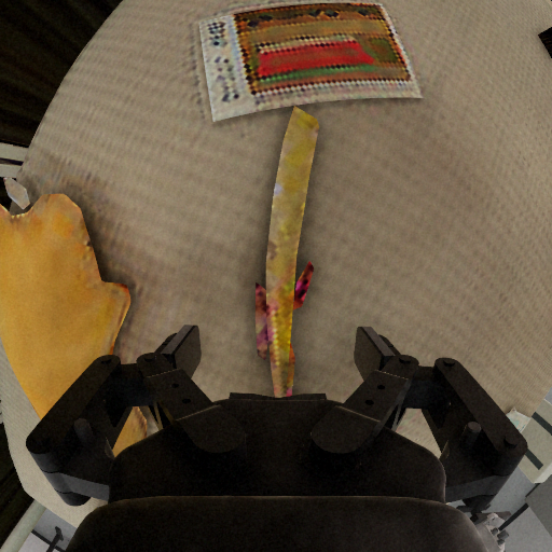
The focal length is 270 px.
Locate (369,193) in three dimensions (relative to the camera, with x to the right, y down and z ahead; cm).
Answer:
(5.6, -5.0, 15.3)

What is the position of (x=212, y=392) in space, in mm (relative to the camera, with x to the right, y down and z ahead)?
(-45, 84, 179)

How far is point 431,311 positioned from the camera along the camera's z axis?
168 millimetres

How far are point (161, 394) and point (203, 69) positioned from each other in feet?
0.59

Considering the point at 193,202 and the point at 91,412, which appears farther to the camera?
the point at 193,202

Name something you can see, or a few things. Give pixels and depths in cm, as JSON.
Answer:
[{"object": "card", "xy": [290, 74], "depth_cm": 13.6}, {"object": "long thin toy", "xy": [286, 240], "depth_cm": 14.8}]

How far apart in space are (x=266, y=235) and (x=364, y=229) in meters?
0.06

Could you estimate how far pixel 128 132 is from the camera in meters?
0.14

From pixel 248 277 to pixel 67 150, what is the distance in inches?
6.57

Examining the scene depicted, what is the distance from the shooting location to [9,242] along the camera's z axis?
12.0cm

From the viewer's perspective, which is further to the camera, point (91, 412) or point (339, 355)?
point (339, 355)

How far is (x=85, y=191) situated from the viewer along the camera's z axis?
5.91 inches

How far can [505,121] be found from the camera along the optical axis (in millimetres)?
139

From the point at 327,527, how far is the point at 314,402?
6.1 centimetres

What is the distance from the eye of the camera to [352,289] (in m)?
0.16

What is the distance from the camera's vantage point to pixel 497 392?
186 mm

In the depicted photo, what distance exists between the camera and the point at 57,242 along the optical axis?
12.8 cm
